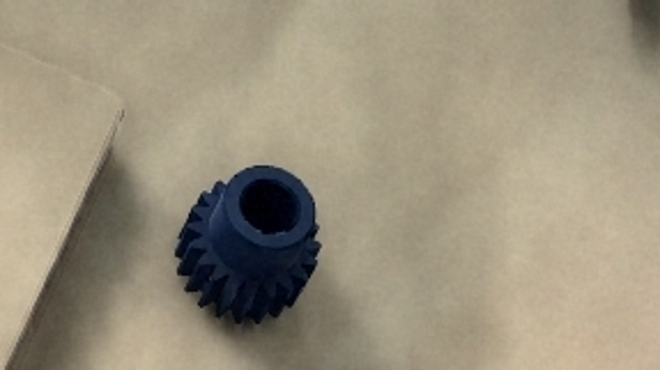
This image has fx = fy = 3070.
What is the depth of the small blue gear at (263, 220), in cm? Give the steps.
Real size ≈ 2.5 cm
Edges: (216, 303), (291, 172)
Size in pixels = √((291 - 216)² + (303 - 172)²) = 151 px
Depth = focal length · real size / size in pixels = 3070 · 2.5 / 151 = 50.8 cm
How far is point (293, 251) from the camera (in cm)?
49.1
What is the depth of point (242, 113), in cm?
52.1
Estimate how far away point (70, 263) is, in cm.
50.3
